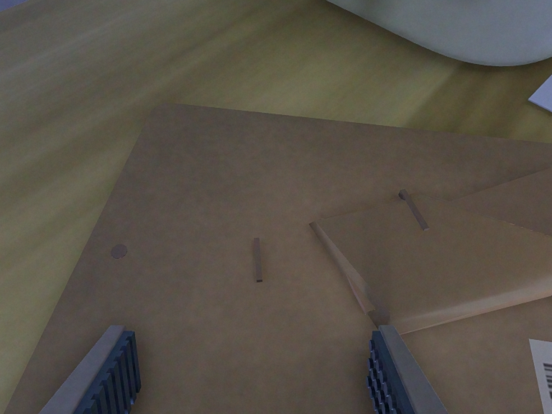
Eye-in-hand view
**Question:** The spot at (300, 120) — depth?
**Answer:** approx. 182 millimeters

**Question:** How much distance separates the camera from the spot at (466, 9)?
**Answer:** approx. 182 millimeters

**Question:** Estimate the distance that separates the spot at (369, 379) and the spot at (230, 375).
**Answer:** approx. 41 millimeters

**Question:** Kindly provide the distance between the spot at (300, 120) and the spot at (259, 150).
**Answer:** approx. 26 millimeters

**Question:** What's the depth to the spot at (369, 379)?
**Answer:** approx. 113 millimeters

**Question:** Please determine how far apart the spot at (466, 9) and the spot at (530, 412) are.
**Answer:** approx. 164 millimeters

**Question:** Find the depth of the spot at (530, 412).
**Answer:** approx. 114 millimeters

